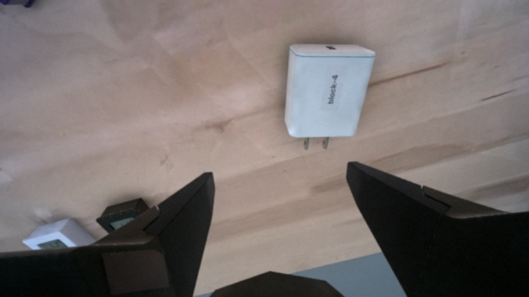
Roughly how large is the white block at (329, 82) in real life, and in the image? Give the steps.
True size ≈ 6.2 cm
Opposite edges: (325, 149), (332, 44)
Apparent size = √((332 − 325)² + (149 − 44)²) = 105 px
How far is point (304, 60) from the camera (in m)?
0.113
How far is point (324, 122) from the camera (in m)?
0.132
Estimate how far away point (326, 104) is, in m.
0.126
